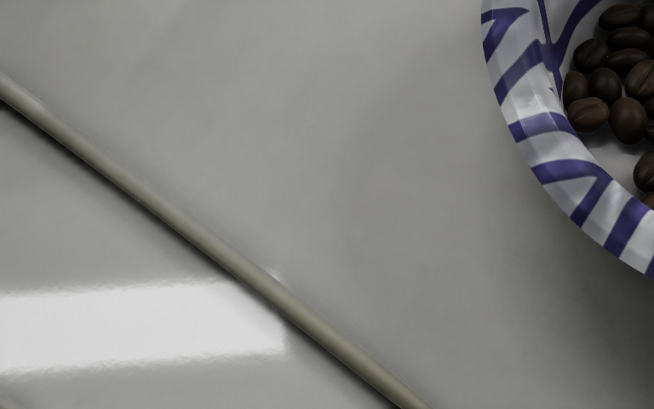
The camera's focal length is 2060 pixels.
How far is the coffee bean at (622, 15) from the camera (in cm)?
54.0
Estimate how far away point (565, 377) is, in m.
0.47
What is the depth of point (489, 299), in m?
0.48
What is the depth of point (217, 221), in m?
0.48
